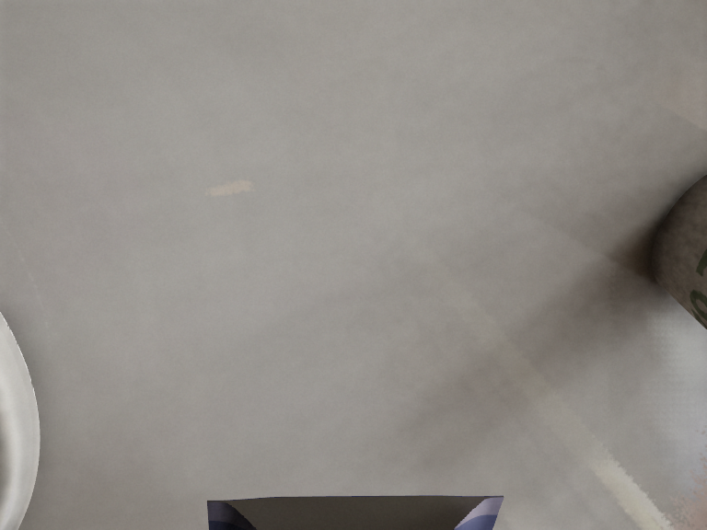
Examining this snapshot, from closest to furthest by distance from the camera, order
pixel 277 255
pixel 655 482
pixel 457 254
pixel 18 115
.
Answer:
pixel 18 115
pixel 277 255
pixel 457 254
pixel 655 482

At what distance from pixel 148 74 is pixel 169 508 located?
0.521 ft

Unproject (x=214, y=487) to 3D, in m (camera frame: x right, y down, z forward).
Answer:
(-0.052, 0.083, 0.232)

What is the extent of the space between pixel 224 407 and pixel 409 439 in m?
0.080

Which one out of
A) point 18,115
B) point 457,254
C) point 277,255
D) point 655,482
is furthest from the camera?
point 655,482

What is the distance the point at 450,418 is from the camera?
0.253 m

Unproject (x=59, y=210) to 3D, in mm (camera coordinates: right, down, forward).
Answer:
(-78, -15, 164)

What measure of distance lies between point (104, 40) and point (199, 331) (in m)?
0.090

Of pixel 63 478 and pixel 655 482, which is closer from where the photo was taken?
pixel 63 478

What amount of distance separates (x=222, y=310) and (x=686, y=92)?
0.557 feet

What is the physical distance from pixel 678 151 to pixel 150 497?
0.744 ft

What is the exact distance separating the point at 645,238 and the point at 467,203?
0.082 m

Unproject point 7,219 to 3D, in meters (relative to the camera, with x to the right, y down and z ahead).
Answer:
(-0.090, -0.012, 0.161)

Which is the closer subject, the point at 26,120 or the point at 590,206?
the point at 26,120

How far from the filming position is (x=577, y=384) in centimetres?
26.7

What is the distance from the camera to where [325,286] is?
0.662 feet

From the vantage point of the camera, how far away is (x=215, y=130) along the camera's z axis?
0.166m

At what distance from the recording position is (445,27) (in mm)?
171

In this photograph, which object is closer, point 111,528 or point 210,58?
point 210,58

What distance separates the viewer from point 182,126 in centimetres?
16.3

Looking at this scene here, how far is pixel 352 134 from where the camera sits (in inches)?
7.03

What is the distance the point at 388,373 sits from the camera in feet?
0.754

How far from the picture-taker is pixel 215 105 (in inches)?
6.41
